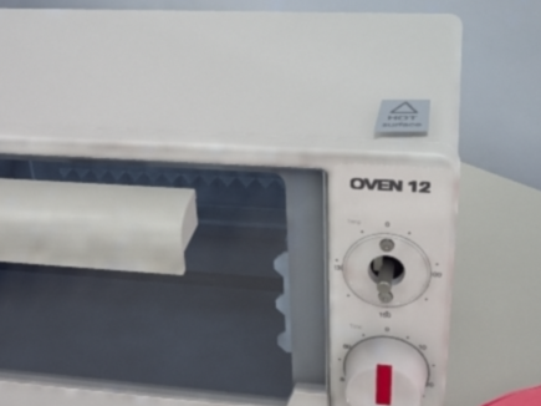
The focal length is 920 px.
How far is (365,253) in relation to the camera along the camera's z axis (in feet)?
1.255

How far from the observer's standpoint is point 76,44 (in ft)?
1.607

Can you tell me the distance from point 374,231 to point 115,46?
189 mm

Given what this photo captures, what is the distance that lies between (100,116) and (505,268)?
323 millimetres

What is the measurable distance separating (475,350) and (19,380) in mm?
259

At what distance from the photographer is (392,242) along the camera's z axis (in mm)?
377

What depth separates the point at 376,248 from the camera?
1.248 feet

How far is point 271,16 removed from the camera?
51.5 centimetres

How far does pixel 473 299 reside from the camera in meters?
0.585

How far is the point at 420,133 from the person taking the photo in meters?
0.374

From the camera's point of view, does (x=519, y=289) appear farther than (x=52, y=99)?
Yes

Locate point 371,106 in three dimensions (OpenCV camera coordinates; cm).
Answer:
(4.3, -4.2, 40.0)

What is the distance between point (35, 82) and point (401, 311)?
205 millimetres

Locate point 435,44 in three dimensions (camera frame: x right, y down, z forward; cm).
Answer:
(8.3, -7.9, 46.5)

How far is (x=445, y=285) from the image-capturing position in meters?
0.383

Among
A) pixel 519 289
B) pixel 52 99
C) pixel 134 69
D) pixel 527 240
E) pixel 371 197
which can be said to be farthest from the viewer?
pixel 527 240

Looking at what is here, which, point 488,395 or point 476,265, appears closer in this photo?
point 488,395

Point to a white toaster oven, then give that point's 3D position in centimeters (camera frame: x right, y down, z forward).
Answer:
[96, 153], at (-7.3, -2.1, 38.4)
